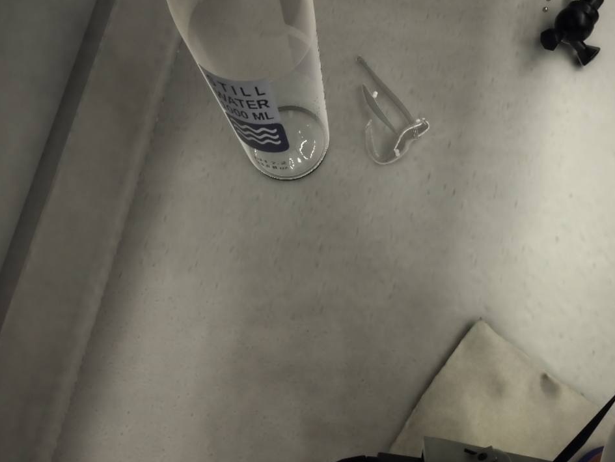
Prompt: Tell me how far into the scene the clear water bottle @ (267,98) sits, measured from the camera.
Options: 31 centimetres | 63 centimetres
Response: 31 centimetres

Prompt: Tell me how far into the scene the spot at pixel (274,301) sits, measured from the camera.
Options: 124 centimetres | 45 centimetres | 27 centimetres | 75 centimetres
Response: 45 centimetres

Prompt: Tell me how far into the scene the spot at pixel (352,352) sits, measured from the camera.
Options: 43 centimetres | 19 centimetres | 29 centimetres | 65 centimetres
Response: 43 centimetres

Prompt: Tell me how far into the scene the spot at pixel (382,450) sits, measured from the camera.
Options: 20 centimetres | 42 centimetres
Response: 42 centimetres

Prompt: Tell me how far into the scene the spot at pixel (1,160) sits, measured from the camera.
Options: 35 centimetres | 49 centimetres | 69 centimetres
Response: 35 centimetres

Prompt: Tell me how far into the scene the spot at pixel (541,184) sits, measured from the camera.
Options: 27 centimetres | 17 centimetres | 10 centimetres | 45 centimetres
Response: 45 centimetres

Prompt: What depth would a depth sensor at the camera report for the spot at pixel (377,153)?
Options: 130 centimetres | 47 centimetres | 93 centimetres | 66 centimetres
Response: 47 centimetres

